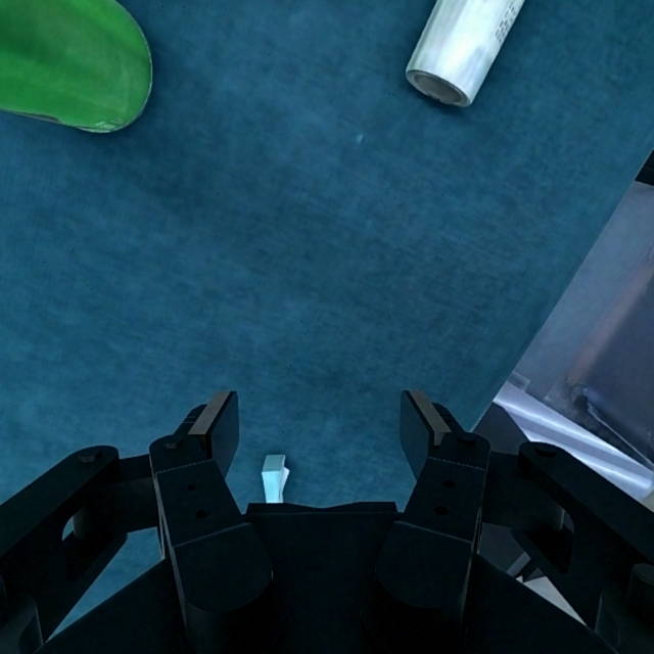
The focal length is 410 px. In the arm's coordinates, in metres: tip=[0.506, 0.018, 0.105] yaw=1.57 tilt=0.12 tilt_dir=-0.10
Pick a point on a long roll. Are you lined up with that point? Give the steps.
Long roll: at (433, 66)
Going straight down, the gripper lands at: (321, 315)
Error right in the picture ≈ 0.054 m
Error up in the picture ≈ 0.133 m
Picture right, in the arm's axes = (cos(yaw), sin(yaw)) = (cos(1.57), sin(1.57)) = (0.001, 1.000)
Picture up, in the arm's axes = (-sin(yaw), cos(yaw)) = (-1.000, 0.001)
Move = error right × picture right + error up × picture up = 0.054 × (0.001, 1.000) + 0.133 × (-1.000, 0.001) = (-0.133, 0.054) m
Target = tip + move = (0.506, 0.018) + (-0.133, 0.054) = (0.373, 0.072) m
Length of the move = √((-0.133)² + 0.054²) = 0.144 m
Lined up (within 0.02 m)? 0.144 ≥ 0.02, so no
